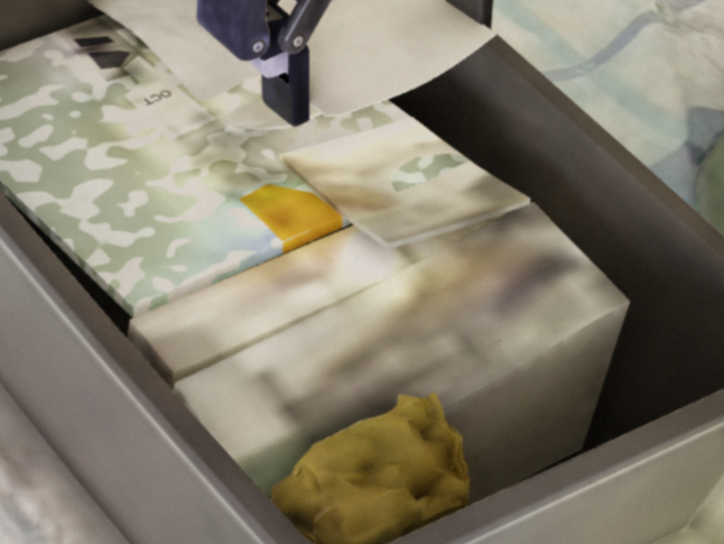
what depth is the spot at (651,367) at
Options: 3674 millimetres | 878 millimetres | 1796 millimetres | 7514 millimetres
878 millimetres
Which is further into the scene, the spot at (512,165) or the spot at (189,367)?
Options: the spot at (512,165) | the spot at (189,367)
the spot at (512,165)
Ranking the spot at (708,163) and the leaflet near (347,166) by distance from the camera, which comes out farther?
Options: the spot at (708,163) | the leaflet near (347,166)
the spot at (708,163)
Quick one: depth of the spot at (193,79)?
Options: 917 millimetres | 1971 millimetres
917 millimetres
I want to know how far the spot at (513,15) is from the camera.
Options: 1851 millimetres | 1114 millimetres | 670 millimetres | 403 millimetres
1114 millimetres
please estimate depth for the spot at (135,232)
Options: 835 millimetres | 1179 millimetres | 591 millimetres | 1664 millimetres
835 millimetres
